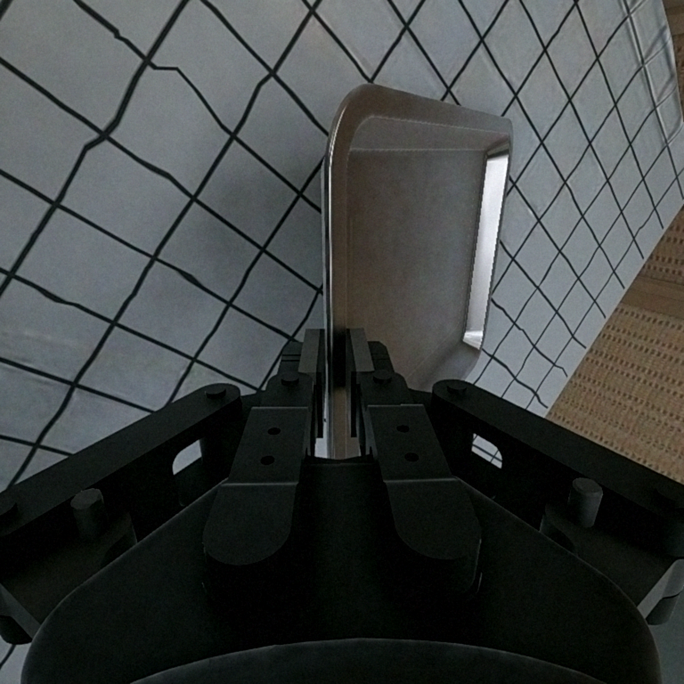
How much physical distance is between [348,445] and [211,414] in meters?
0.12

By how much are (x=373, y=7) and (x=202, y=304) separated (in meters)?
0.19

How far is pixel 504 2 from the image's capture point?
0.28 metres

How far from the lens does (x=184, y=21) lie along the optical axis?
20.2 centimetres

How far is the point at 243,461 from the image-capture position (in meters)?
0.08

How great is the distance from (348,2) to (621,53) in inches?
9.84

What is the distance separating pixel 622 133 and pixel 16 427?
1.618 feet

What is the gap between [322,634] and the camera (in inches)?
2.25

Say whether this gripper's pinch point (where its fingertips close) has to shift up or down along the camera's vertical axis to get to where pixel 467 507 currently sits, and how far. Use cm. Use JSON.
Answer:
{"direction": "down", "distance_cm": 1.7}

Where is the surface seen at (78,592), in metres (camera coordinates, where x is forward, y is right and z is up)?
(0.063, -0.037, -0.035)

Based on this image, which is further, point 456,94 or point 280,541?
point 456,94

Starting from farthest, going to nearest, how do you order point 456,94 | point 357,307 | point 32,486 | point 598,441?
1. point 598,441
2. point 456,94
3. point 357,307
4. point 32,486

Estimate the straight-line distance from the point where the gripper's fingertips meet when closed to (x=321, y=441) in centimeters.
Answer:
18.8

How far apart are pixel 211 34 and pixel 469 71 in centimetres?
16.7

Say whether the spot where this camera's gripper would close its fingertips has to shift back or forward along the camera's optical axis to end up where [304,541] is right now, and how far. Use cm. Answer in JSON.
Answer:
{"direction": "back", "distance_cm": 8.6}

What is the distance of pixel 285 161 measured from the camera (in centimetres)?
24.7

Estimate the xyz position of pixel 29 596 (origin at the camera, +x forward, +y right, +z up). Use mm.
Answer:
(69, -48, -39)

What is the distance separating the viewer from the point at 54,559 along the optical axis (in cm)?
7.5

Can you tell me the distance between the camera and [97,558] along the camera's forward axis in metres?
0.08

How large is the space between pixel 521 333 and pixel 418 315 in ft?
0.65

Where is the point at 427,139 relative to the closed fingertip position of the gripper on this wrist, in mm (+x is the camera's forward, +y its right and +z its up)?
(46, 41, 98)

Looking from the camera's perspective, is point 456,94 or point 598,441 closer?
point 456,94

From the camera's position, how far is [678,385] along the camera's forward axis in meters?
0.87

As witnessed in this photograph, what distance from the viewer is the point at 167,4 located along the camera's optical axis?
19.7 centimetres

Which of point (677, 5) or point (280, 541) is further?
point (677, 5)

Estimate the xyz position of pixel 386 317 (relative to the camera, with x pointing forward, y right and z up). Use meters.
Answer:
(0.219, 0.022, 0.012)

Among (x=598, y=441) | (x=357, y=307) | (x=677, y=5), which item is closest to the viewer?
(x=357, y=307)
